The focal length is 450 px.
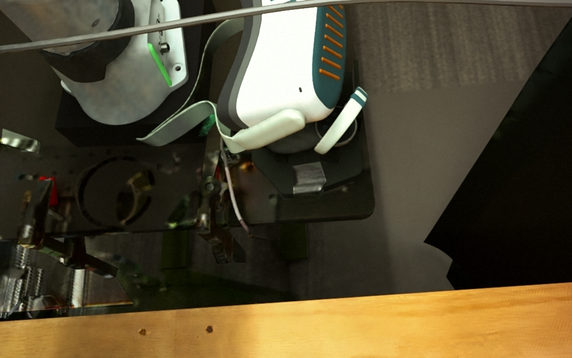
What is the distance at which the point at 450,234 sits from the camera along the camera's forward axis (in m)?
1.132

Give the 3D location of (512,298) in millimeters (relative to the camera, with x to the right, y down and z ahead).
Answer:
(254, 135, 506)

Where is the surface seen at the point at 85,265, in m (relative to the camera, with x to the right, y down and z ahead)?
(-0.306, 0.132, 0.687)

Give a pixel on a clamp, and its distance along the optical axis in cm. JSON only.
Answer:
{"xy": [32, 232], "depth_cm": 57.0}

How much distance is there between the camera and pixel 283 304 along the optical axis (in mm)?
531

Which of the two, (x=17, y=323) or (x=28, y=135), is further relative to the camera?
(x=28, y=135)

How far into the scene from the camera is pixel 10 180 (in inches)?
26.84

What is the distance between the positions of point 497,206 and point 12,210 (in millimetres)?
863

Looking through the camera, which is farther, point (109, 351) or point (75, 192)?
point (75, 192)

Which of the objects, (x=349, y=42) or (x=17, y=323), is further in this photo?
(x=349, y=42)

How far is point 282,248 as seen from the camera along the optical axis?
1.231 meters

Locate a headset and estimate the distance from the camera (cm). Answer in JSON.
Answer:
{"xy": [298, 92], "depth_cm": 42.5}

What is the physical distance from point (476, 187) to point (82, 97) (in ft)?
2.471

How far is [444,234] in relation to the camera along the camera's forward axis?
1.154 m

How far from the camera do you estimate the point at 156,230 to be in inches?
24.85

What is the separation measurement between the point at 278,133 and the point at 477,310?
0.976 ft

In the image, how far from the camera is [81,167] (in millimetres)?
677

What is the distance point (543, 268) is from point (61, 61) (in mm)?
884

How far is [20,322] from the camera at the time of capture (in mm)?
556
